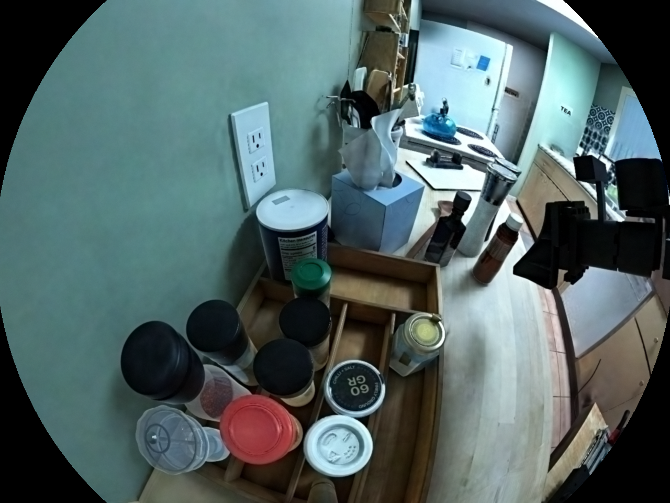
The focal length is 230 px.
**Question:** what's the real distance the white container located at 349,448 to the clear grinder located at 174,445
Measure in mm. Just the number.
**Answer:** 133

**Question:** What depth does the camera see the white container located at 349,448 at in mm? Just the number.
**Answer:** 127

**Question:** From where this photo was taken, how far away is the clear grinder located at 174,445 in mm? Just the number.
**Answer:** 101

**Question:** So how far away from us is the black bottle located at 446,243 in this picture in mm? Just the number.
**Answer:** 357

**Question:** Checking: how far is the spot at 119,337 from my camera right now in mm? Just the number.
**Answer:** 130

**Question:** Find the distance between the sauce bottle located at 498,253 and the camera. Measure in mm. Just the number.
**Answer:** 337

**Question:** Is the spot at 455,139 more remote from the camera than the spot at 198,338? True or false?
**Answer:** true

